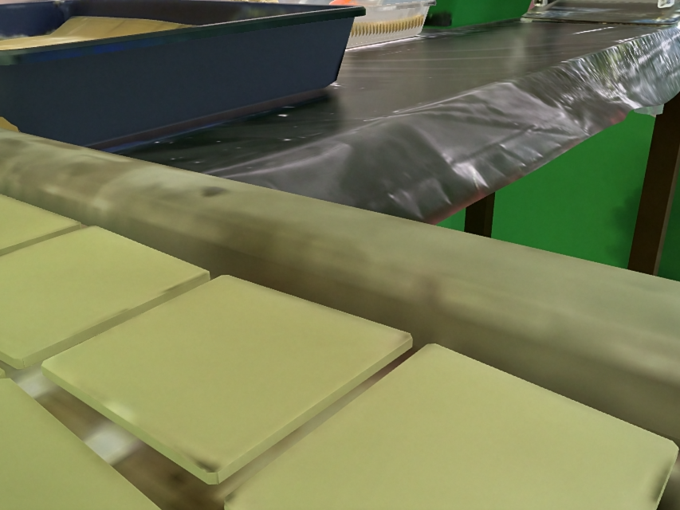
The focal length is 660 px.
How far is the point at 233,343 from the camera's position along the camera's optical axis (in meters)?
0.11

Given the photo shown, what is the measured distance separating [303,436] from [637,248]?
1.25 m

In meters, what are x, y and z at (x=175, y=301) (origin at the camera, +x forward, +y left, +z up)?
(0.122, 0.031, -0.009)

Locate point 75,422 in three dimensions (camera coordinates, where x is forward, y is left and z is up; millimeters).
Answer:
(94, 38, -24)

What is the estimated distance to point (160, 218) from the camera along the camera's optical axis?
151 millimetres

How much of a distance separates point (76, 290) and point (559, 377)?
89 mm

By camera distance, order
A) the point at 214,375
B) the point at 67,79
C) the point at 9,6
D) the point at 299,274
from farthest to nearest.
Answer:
the point at 9,6 > the point at 67,79 > the point at 299,274 > the point at 214,375

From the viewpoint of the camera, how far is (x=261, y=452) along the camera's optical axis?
0.09 m

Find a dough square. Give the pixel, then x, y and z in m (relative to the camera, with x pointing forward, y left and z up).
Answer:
(247,346), at (0.108, 0.015, -0.015)

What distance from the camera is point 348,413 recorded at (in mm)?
91

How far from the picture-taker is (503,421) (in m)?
0.09

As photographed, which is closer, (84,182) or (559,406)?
(559,406)

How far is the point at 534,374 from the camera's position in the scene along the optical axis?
10.2 centimetres

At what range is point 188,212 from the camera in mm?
149

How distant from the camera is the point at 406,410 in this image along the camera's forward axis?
0.09 m

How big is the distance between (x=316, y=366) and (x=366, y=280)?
2.3 cm

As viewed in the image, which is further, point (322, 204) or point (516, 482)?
point (322, 204)
